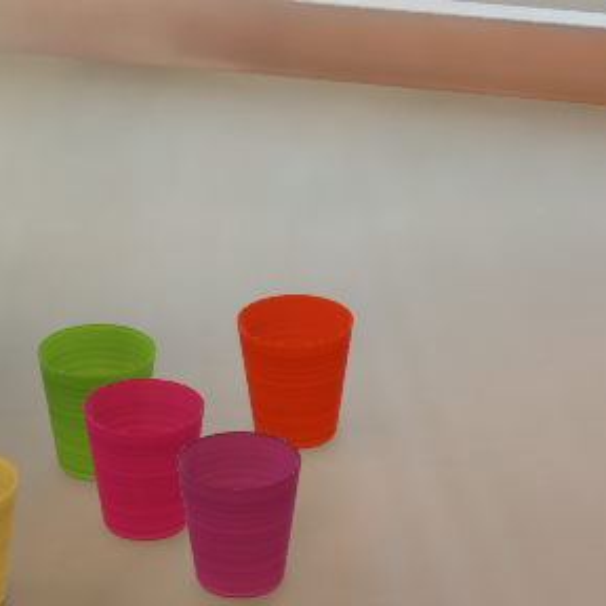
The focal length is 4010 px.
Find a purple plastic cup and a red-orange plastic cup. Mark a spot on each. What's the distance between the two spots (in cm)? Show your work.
Purple plastic cup: at (228, 541), depth ≈ 241.0 cm
Red-orange plastic cup: at (278, 335), depth ≈ 263.5 cm
Gap across the image ≈ 12.7 cm
Depth gap = 263.5 - 241.0 = 22.5 cm
Total distance = √(gap across the image² + depth gap²) = √(12.7² + 22.5²) = 25.8 cm
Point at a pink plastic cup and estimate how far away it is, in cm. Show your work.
Position in the image: (125, 451)
Edge pixels: (143, 378), (143, 540)
Apparent span = 540 - 378 = 162 px
Real span ≈ 10.3 cm
Depth = focal length · real span / apparent span = 4010 · 10.3 / 162 = 255.0 cm
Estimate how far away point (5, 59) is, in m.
3.21
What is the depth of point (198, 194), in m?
2.97
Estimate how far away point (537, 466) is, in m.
2.58
